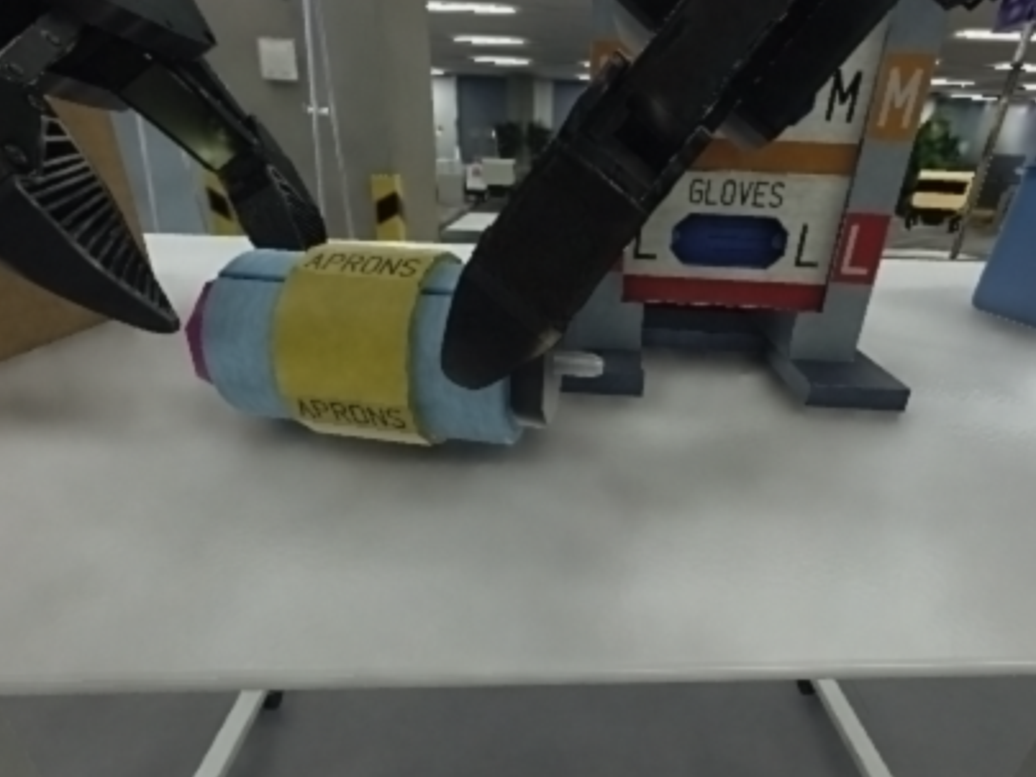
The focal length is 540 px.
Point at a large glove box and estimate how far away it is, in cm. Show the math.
Position in the image: (785, 229)
Endpoints: (732, 305), (739, 171)
Apparent size = sqrt((739 - 732)**2 + (305 - 171)**2) = 134 px
Real size ~ 6.5 cm
Distance from the camera = focal length * real size / apparent size = 540 * 6.5 / 134 = 26.2 cm
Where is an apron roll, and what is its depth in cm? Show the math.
Position in the image: (247, 329)
Endpoints: (245, 412), (255, 249)
Apparent size = sqrt((255 - 245)**2 + (412 - 249)**2) = 163 px
Real size ~ 6.2 cm
Distance from the camera = focal length * real size / apparent size = 540 * 6.2 / 163 = 20.5 cm
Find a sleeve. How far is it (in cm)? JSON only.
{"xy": [355, 337], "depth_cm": 17.9}
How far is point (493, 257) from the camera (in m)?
0.120
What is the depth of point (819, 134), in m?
0.250
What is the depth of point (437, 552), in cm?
16.2
